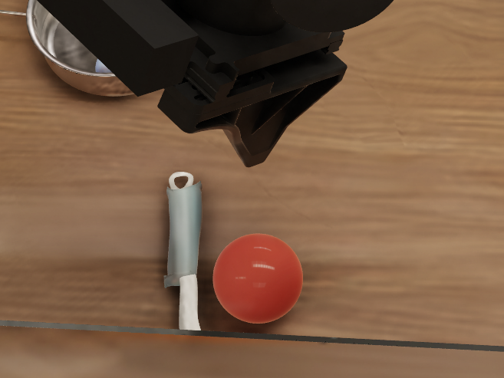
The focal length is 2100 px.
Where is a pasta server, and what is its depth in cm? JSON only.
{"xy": [186, 275], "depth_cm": 108.7}
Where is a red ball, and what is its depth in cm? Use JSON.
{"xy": [266, 294], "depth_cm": 104.6}
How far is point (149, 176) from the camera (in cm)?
113.5
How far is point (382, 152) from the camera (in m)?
1.14
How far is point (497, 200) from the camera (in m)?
1.11
